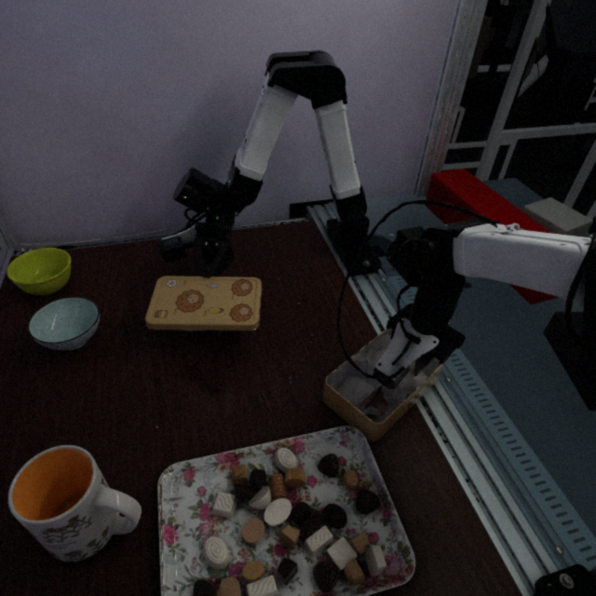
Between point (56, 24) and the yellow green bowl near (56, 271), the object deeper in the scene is the yellow green bowl near (56, 271).
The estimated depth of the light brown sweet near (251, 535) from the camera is 0.552 m.
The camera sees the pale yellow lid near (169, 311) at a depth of 0.757 m.
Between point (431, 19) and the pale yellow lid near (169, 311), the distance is 0.844 m.
